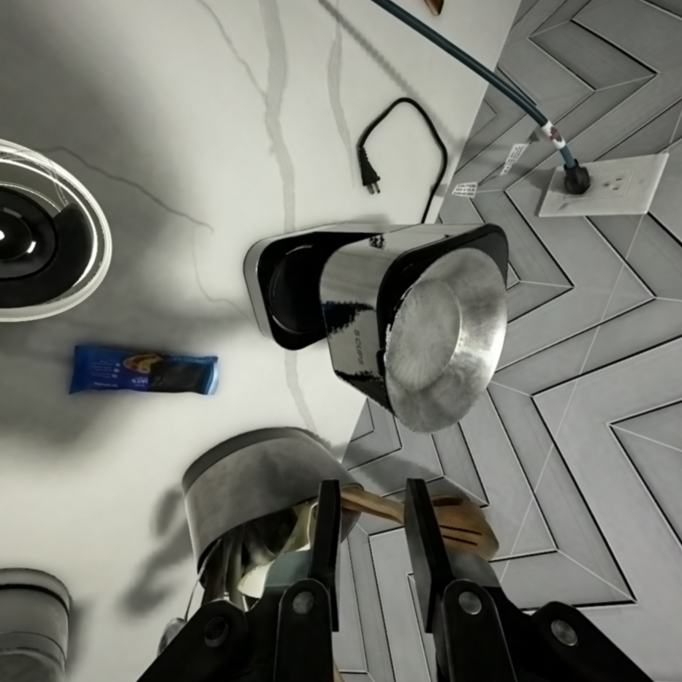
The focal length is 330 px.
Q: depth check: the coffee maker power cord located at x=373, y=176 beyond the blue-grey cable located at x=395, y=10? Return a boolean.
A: True
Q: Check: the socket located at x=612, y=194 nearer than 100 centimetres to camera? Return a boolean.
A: True
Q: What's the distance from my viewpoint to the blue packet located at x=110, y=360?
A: 345 millimetres or so.
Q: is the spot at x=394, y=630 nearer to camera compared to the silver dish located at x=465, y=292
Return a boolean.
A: False
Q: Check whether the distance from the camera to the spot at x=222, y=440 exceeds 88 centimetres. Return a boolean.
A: False
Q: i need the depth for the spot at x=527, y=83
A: The camera is 548 millimetres from the spot at x=527, y=83.
